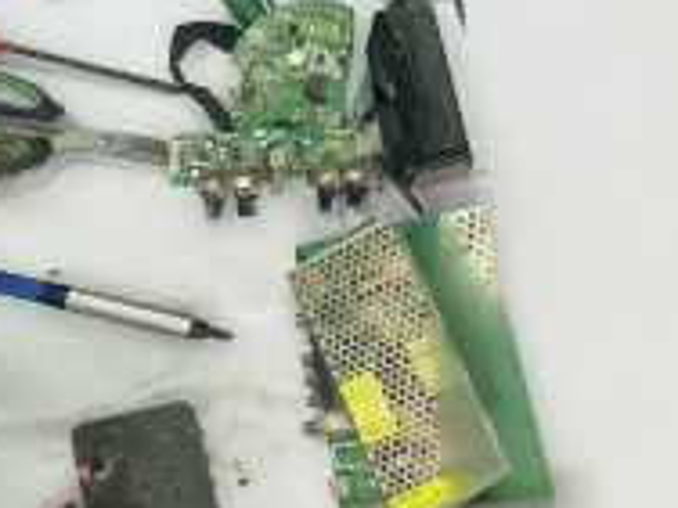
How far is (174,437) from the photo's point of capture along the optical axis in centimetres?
99.0

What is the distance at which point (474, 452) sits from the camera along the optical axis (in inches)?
34.90

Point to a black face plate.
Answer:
[142,473]

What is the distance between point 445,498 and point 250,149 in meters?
0.282

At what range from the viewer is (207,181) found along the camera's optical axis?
3.319 ft

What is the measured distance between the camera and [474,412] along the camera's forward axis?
89.2 cm

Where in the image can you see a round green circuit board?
(301, 70)

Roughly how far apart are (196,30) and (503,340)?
29.9cm

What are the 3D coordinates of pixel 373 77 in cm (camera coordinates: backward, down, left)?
(-102.3, -12.0, -2.4)

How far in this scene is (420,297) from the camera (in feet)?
3.013

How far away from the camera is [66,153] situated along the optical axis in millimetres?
1027

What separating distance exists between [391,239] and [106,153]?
0.220 m

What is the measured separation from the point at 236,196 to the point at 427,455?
0.234m

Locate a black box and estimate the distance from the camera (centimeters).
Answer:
(409, 124), 101.1 centimeters

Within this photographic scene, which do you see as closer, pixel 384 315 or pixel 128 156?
pixel 384 315

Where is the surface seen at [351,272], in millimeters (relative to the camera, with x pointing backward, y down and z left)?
(-934, 11, -8)

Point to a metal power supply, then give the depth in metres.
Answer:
(394, 344), 0.915 metres

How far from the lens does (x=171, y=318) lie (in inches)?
39.15

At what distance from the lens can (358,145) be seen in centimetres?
100.7
